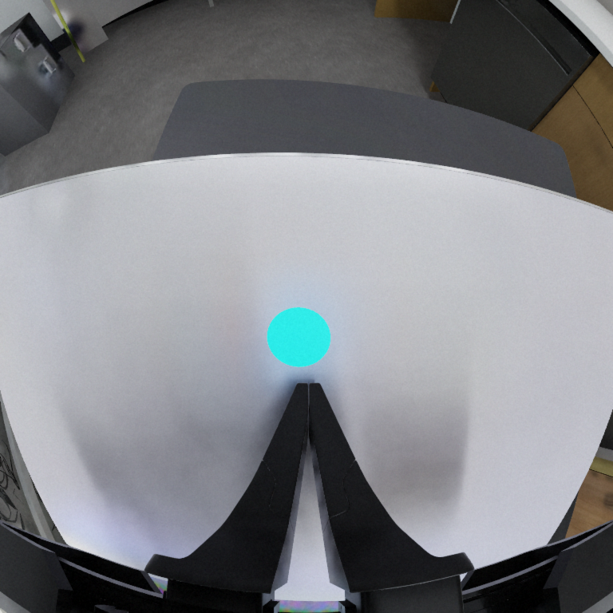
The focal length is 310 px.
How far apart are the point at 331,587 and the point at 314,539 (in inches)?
2.31

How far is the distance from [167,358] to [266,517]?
0.076 meters

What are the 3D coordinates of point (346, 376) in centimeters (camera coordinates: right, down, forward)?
(1.5, 2.7, 11.6)

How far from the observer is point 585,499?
699mm

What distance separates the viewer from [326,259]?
0.358ft

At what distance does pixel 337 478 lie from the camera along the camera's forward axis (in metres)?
0.076

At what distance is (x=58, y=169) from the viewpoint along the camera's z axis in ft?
4.039

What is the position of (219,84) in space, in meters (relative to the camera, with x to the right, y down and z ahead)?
(-0.123, -0.312, 0.350)

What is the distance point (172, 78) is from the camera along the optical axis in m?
1.306

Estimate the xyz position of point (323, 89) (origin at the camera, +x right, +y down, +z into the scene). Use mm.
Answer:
(23, -287, 345)

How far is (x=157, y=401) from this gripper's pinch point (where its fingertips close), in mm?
66

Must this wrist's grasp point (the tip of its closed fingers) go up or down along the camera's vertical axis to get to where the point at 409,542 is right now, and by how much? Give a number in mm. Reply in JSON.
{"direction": "down", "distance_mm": 23}

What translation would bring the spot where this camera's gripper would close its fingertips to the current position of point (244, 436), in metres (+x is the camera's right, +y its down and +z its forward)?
(-0.026, 0.023, 0.008)

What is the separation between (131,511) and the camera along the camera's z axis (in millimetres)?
134

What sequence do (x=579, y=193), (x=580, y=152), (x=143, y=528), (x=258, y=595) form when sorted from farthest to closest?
(x=579, y=193), (x=580, y=152), (x=143, y=528), (x=258, y=595)

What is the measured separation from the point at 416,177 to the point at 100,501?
0.235m

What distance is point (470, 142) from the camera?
0.333 metres

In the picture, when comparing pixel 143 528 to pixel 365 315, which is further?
pixel 143 528

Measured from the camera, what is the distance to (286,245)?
10.9 cm

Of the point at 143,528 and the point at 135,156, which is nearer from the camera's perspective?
the point at 143,528

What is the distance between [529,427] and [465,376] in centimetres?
5.6

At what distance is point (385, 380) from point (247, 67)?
1.791 meters

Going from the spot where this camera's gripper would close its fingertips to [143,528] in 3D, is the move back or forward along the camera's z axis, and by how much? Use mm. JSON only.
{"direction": "forward", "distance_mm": 23}

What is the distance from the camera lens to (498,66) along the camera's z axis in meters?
0.722

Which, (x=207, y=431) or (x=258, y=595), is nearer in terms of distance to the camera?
(x=258, y=595)

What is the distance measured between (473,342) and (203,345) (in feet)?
0.351

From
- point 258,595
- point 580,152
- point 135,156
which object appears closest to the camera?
point 258,595
